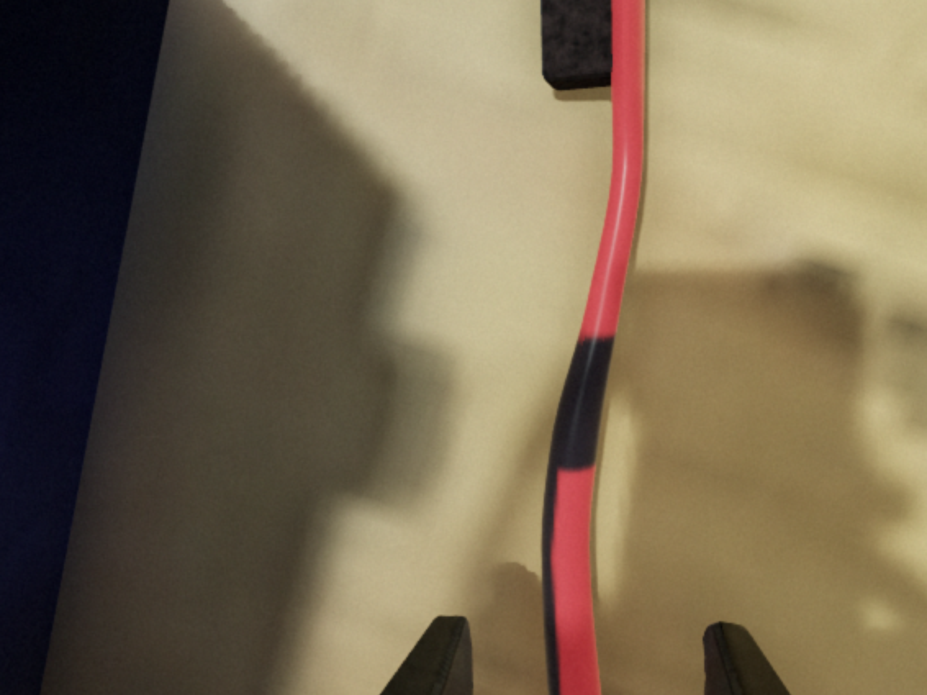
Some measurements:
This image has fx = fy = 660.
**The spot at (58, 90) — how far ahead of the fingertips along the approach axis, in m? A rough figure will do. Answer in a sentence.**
The axial distance from the jaws to the spot at (58, 90) is 0.03 m.

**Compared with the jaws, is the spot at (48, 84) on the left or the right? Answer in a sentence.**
For alignment with the spot at (48, 84), the direction of travel is left.

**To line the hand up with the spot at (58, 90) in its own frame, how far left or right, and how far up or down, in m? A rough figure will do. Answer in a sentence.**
To center the spot at (58, 90) on the tool axis, the gripper moves 0.08 m to the left and 0.07 m up.

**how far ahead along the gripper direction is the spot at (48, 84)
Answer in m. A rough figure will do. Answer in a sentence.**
The approach depth from the fingertips to the spot at (48, 84) is about 0.03 m.

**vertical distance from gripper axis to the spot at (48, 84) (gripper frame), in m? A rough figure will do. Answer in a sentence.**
The gripper's vertical error to the spot at (48, 84), expressed in its own frame, is 0.07 m up.

